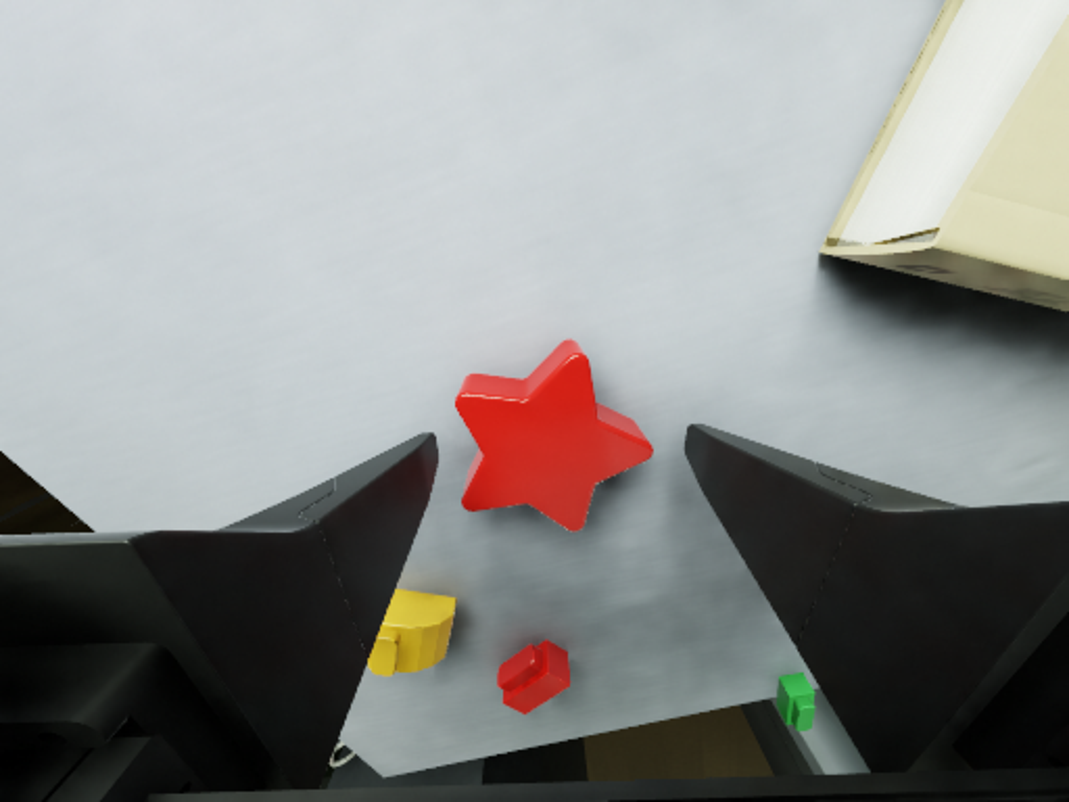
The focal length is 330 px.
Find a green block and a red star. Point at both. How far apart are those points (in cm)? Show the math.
Green block: at (802, 717), depth ≈ 16.9 cm
Red star: at (552, 458), depth ≈ 10.1 cm
Difference in the image plane ≈ 19.6 cm
Depth difference = 16.9 − 10.1 = 6.8 cm
Distance = √(difference in the image plane² + depth difference²) = √(19.6² + 6.8²) = 20.7 cm
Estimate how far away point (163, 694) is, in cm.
3.7
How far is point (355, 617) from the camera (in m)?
0.065
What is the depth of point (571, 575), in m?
0.147
